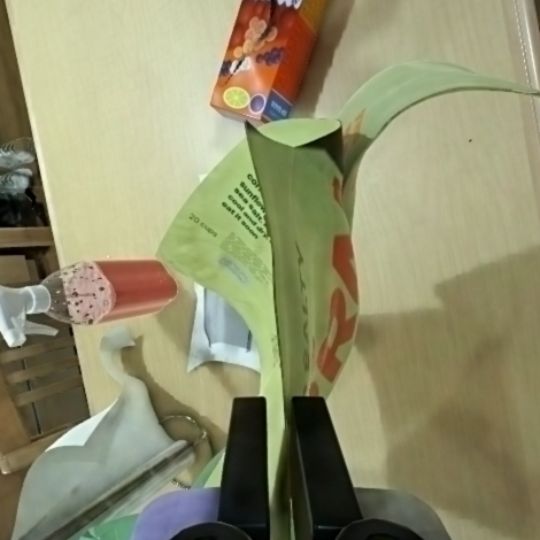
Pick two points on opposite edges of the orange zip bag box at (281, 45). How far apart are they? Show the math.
Physical size ≈ 9.3 cm
Edges: (233, 29), (310, 55)
Size in pixels = √((310 − 233)² + (55 − 29)²) = 81 px
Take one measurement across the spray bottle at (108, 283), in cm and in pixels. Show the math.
Physical size ≈ 8.4 cm
Edges: (105, 259), (114, 321)
Size in pixels = √((114 − 105)² + (321 − 259)²) = 63 px
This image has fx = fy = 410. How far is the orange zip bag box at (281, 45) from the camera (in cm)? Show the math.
Distance from the camera = focal length × physical size ÷ size in pixels = 410 × 9.3 ÷ 81 = 47.1 cm
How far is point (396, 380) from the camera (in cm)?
48.6
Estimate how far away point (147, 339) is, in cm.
66.8
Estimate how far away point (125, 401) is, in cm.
60.8
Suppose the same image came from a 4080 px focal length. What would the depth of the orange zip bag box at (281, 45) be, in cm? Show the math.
Distance from the camera = focal length × physical size ÷ size in pixels = 4080 × 9.3 ÷ 81 = 468.4 cm
